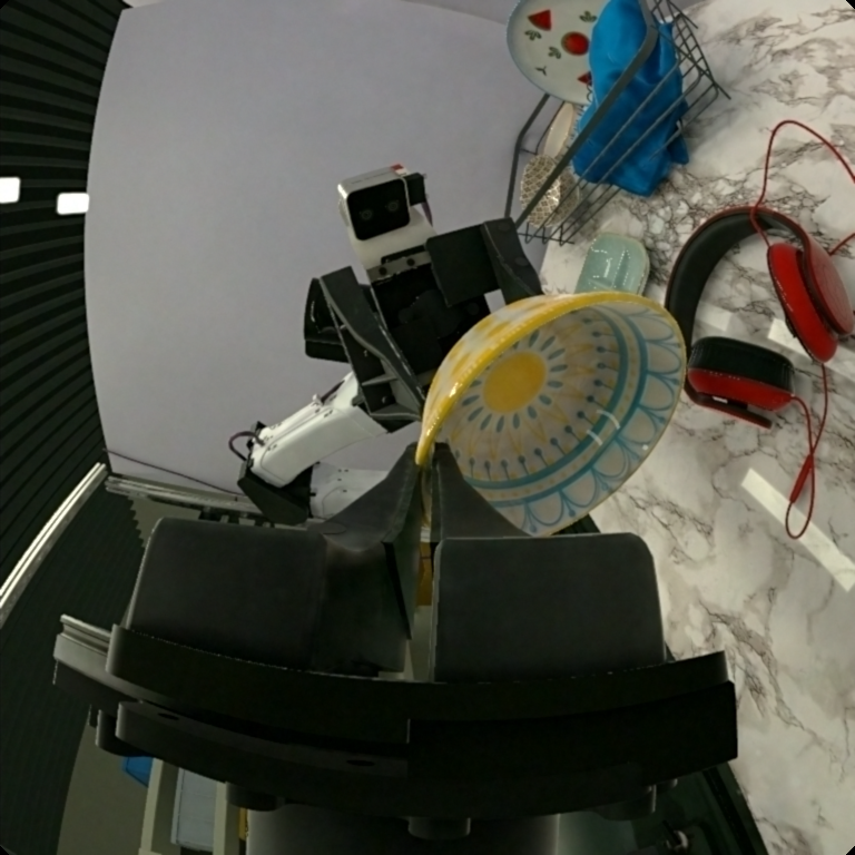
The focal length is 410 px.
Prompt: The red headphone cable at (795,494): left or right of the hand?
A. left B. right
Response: B.

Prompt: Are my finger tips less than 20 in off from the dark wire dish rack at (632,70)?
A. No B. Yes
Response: B.

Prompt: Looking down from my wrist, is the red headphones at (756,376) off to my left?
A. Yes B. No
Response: B.

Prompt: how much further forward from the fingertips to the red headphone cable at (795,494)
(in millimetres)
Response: 10 mm.

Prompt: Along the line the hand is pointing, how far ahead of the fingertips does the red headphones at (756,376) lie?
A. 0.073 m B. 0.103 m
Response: A.

